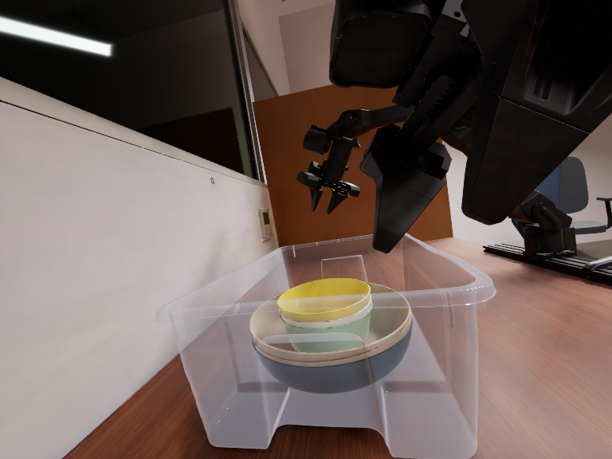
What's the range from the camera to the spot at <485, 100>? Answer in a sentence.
The spot at <485, 100> appears at a camera distance of 8.0 cm.
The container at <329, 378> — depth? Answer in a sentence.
The container at <329, 378> appears at a camera distance of 21.5 cm.
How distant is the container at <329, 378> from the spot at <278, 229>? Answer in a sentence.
The vector from the spot at <278, 229> to the container at <329, 378> has a length of 102.8 cm.
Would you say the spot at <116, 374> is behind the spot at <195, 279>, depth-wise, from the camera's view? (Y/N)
N.
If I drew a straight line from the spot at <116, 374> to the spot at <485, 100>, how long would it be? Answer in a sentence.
A string stretched from the spot at <116, 374> to the spot at <485, 100> would measure 44.2 cm.
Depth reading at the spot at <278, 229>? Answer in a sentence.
The camera depth at the spot at <278, 229> is 122.4 cm.
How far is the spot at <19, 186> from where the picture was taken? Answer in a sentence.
The range from the camera to the spot at <19, 186> is 24.8 cm.
